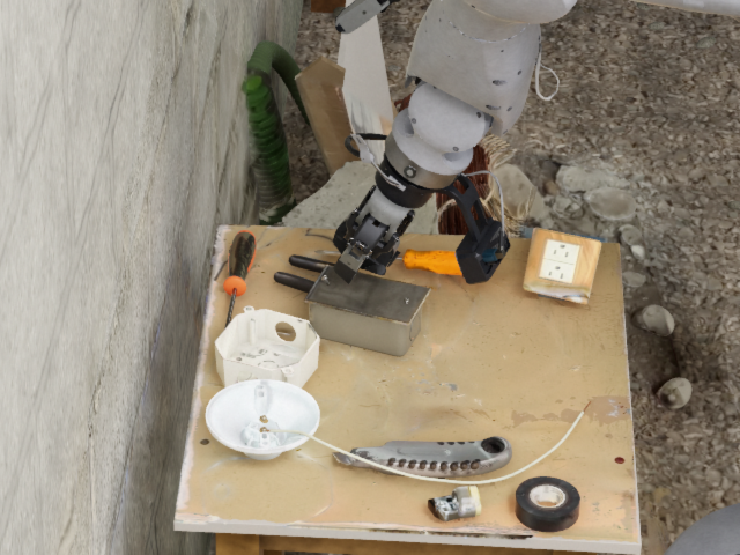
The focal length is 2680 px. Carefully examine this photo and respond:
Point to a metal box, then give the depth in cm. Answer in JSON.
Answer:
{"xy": [374, 328], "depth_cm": 261.1}

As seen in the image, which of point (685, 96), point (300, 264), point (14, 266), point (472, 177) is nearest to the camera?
point (14, 266)

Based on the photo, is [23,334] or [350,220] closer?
[23,334]

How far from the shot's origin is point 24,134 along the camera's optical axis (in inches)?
74.62

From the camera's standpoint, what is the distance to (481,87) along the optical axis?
234.0 centimetres

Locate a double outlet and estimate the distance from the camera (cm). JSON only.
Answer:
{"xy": [553, 258], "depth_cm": 271.9}

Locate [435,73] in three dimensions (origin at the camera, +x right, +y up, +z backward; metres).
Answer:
(0.057, 0.180, -2.361)

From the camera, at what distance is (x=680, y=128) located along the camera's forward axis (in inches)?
171.48

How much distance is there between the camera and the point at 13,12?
5.982 feet

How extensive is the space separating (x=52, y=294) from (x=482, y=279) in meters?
0.602

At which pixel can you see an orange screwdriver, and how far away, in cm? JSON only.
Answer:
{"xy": [449, 266], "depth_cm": 272.8}

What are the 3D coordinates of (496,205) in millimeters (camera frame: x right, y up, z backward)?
(189, 108, -4002)

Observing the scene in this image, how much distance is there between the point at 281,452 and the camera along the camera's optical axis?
2.493m

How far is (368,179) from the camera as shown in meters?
3.396

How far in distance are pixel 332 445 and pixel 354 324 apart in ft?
0.674

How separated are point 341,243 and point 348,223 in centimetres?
6.7

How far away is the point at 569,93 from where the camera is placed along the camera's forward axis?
4.441 metres

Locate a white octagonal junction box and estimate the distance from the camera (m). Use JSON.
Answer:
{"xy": [257, 335], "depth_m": 2.634}

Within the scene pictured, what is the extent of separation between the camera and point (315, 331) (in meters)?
2.594

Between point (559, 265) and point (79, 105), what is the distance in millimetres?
719

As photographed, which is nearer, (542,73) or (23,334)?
(23,334)
